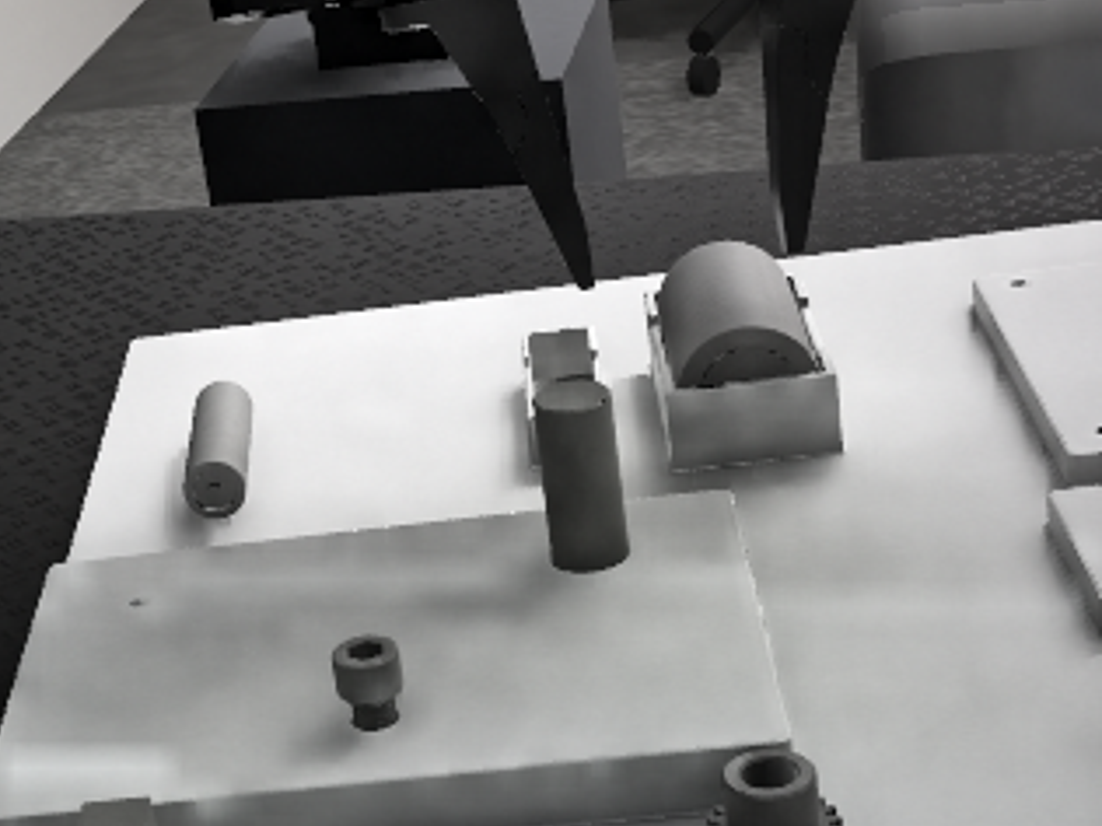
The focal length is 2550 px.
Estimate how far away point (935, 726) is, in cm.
47.3
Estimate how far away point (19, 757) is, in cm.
49.1
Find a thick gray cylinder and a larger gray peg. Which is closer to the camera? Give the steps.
Thick gray cylinder: pixel (739, 313), depth ≈ 58.5 cm
Larger gray peg: pixel (592, 456), depth ≈ 51.4 cm
Comparison: 51.4 < 58.5
Answer: larger gray peg
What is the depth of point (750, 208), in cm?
76.4
